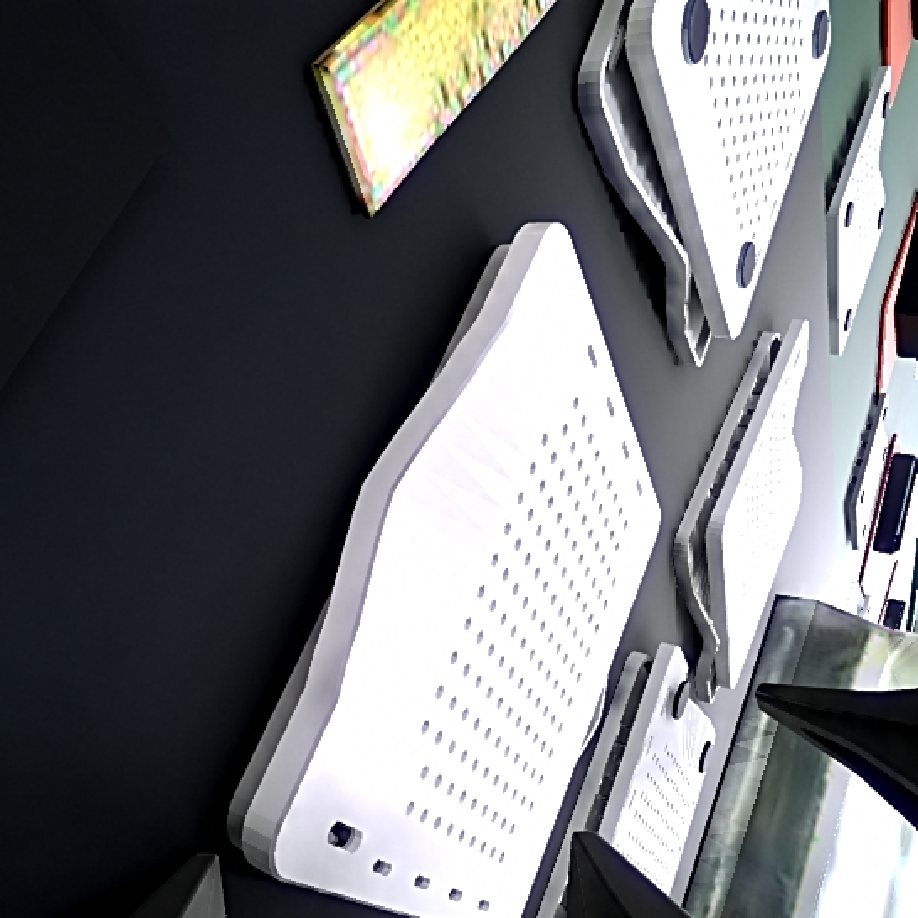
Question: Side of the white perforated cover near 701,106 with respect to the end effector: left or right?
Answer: Right

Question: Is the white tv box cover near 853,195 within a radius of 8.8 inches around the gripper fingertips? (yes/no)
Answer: No

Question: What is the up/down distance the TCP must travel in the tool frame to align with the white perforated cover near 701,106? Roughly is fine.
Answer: 4 inches up

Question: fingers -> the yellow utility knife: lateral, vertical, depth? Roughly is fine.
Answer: 0 inches to the right, 4 inches up and 2 inches forward

